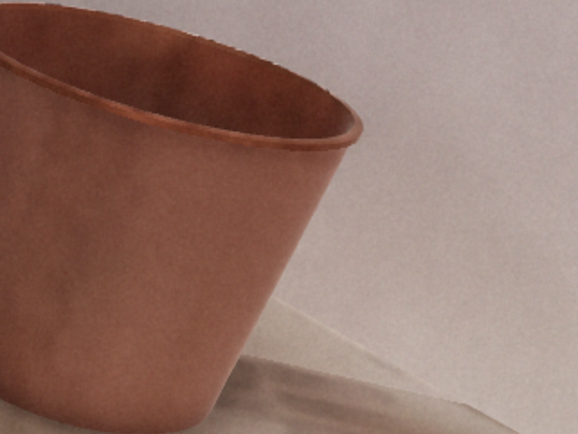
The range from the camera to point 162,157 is 19 in.
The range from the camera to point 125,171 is 19 in.
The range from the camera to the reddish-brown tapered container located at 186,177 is 19 in.
